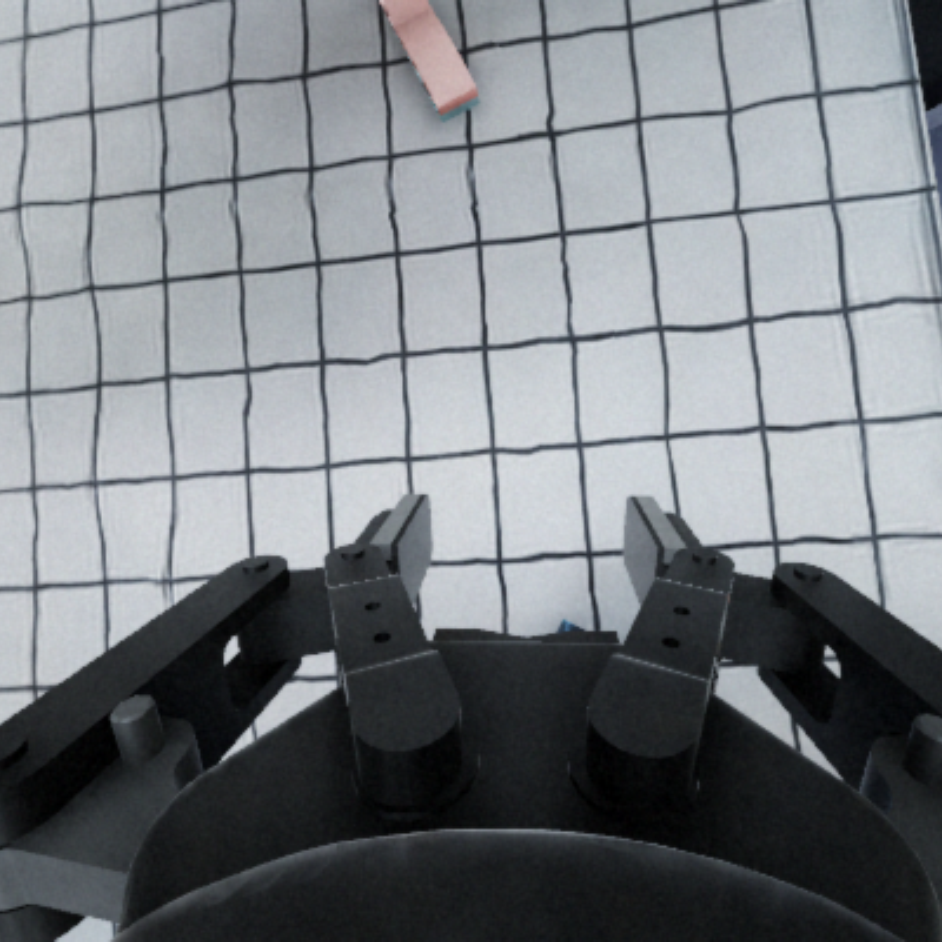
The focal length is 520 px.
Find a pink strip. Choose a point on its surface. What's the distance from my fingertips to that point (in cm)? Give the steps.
Where the fingertips would meet: pixel (527, 529), depth ≈ 15.4 cm
Pink strip: pixel (420, 34), depth ≈ 24.1 cm
Forward = object depth - fingertip depth = 24.1 - 15.4 = 8.7 cm
Right of the fingertips ≈ -4.7 cm
Down from the fingertips ≈ -21.9 cm
Straight-line distance = √(forward² + right² + down²) = √(8.7² + (-4.7)² + (-21.9)²) = 24.0 cm
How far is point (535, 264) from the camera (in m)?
0.234
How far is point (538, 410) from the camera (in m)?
0.229
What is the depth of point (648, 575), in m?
0.125
